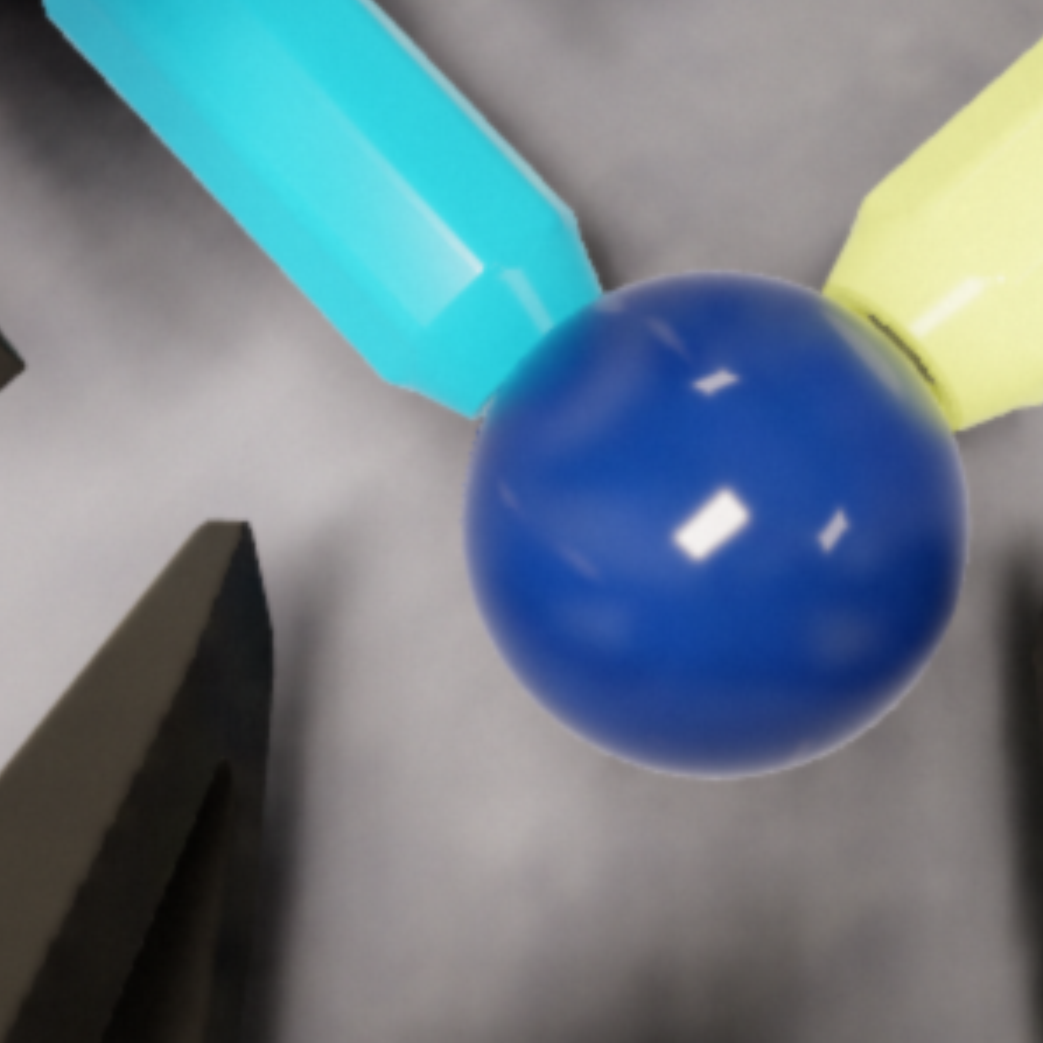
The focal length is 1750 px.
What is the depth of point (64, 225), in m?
0.14
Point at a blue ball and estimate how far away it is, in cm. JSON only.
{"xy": [771, 530], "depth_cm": 10.3}
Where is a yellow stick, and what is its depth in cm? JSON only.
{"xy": [992, 299], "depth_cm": 11.5}
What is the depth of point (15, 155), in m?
0.15
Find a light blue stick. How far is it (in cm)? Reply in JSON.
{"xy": [460, 288], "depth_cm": 12.3}
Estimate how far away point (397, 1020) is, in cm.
12.8
